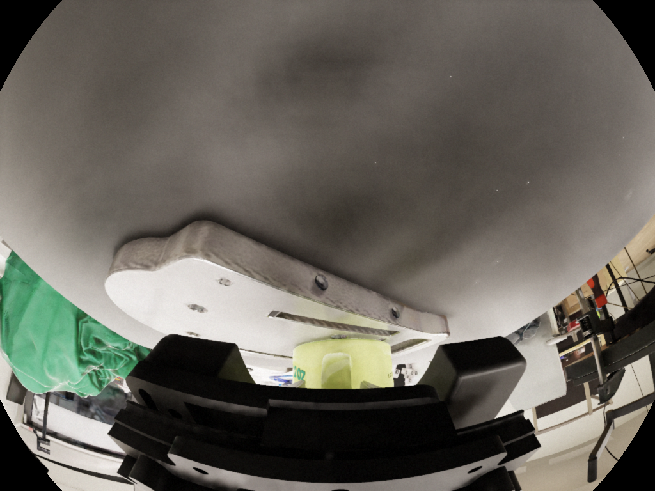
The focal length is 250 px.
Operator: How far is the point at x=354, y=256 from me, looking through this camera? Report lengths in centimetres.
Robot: 12.7
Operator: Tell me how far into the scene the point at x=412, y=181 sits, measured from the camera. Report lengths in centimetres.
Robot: 8.9
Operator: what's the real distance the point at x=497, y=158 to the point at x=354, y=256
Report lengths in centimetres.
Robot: 8.2
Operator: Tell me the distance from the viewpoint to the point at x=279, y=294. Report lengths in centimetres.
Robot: 11.5
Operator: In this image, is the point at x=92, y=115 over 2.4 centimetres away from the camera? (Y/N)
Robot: Y
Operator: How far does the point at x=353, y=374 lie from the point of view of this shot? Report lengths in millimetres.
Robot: 156
